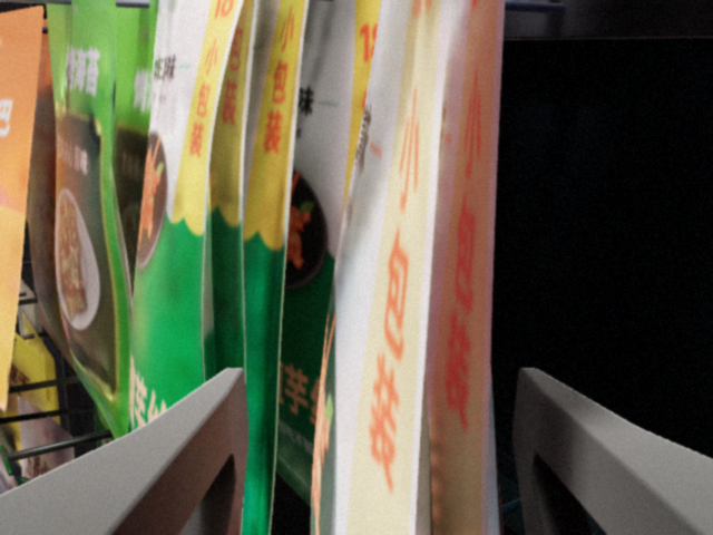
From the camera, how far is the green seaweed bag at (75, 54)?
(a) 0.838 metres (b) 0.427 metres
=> (b) 0.427 metres
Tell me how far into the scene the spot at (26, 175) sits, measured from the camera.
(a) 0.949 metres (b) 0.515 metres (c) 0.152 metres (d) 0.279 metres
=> (b) 0.515 metres
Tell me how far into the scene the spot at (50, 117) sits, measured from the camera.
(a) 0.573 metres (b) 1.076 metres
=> (a) 0.573 metres
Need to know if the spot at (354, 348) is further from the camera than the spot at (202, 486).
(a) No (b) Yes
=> (b) Yes
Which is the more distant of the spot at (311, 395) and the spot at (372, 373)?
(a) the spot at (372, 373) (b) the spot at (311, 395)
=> (b) the spot at (311, 395)
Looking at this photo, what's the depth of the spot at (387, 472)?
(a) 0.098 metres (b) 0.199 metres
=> (a) 0.098 metres
